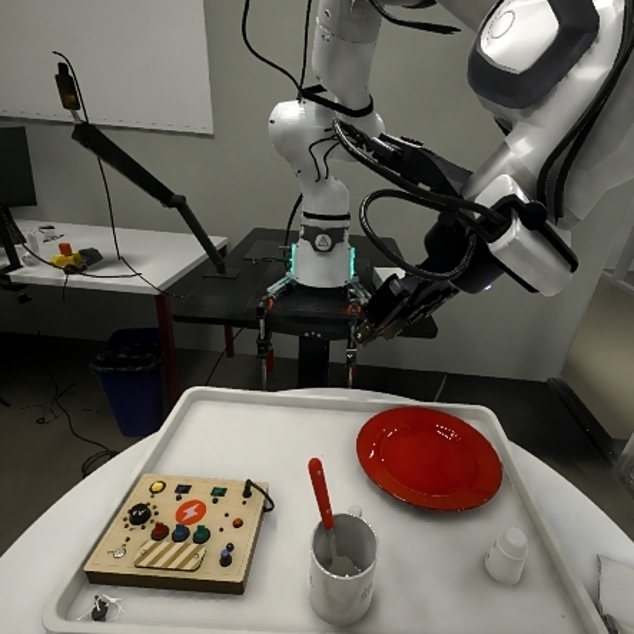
Let me know the length of the small white container. [centimetres] A rough figure will do.
Answer: approximately 8 centimeters
I'm curious how wide the wooden busy board seen at (142, 540) is. [centimetres] A rough figure will do.
Answer: approximately 20 centimeters
What's farther from the viewpoint: the red plate seen at (418, 438) or the small white container?
Answer: the red plate
